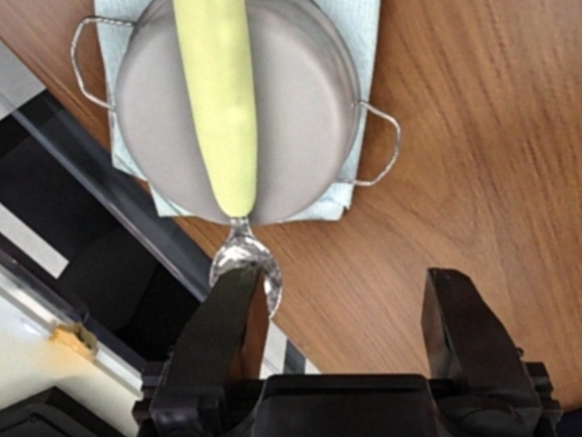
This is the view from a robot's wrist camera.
Depth comparison between the surface at x=225, y=278 and the surface at x=269, y=170: which is farther?
a) the surface at x=269, y=170
b) the surface at x=225, y=278
a)

Depth of the surface at x=571, y=166 minus depth of the green-handled utensil at x=230, y=71?
a) 3.0 cm
b) 4.5 cm
c) 6.6 cm
c)

how far away is the surface at x=19, y=315 from the camera in this shot
a) 30.6 cm
b) 52.0 cm
a)

So how far away from us is the surface at x=544, y=361 in this picture?
a) 44.0 cm
b) 30.0 cm
c) 64.4 cm
d) 20.5 cm
b)

Which has more distance from the camera: the surface at x=227, y=91 or the surface at x=382, y=52?
a) the surface at x=382, y=52
b) the surface at x=227, y=91
a)

Give me the direct distance from the green-handled utensil at x=230, y=71 to the surface at x=544, y=361.
a) 26.6 cm
b) 48.9 cm
c) 14.4 cm
a)

how far is the surface at x=227, y=91 from the surface at x=382, y=52 in real life
a) 7.9 cm
b) 3.8 cm
c) 16.4 cm
d) 1.8 cm
a)

